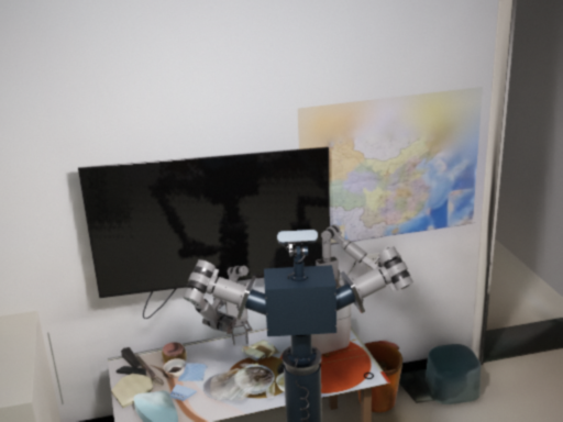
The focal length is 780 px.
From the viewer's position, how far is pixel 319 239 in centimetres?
375.5

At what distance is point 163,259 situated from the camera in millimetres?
3573

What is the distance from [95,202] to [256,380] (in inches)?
41.71

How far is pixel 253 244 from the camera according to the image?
366.8 cm

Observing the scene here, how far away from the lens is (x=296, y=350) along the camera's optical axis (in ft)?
10.255

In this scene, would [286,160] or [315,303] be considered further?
[286,160]

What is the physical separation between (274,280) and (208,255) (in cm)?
70.2

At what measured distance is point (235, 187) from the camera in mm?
3521

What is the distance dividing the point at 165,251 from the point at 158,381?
60.1cm

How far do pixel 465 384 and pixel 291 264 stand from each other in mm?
1186

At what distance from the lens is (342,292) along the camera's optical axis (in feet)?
9.968

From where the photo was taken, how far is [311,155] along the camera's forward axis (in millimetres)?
3558

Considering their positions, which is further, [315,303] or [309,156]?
[309,156]

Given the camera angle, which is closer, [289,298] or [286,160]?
[289,298]

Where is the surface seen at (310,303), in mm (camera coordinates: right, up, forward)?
(112, -356, 2980)

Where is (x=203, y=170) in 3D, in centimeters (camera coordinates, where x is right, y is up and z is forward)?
(-34.4, 17.8, 344.5)

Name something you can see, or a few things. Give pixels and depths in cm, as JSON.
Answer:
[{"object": "dark teal stool", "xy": [445, 367], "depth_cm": 411.0}, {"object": "white bowl", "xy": [174, 367], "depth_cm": 361.8}, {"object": "pale yellow-green cloth", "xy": [131, 382], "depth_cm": 355.3}]

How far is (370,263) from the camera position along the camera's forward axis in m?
3.456
